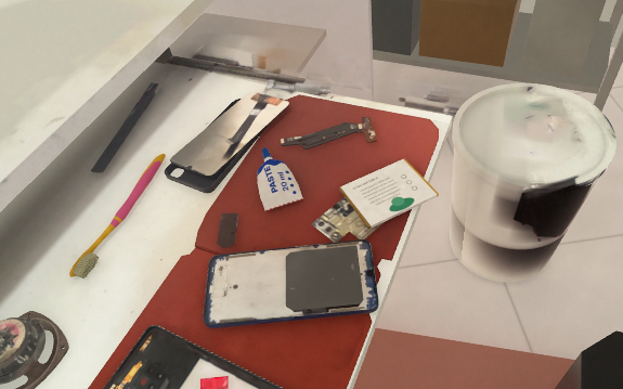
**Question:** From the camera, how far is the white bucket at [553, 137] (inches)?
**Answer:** Around 42.9 inches.

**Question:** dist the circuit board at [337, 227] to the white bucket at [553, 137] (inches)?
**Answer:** ~30.9 inches

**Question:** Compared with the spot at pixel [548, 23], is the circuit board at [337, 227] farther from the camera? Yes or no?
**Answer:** No

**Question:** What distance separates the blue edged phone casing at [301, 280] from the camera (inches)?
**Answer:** That's 18.5 inches.

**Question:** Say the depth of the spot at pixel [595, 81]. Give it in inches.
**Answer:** That's 64.1 inches.

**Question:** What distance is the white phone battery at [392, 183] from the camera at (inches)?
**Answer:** The camera is 21.1 inches from the white phone battery at [392, 183].

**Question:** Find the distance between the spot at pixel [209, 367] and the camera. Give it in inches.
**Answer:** Its depth is about 16.9 inches.

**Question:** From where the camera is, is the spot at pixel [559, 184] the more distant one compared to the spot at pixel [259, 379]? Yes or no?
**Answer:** Yes

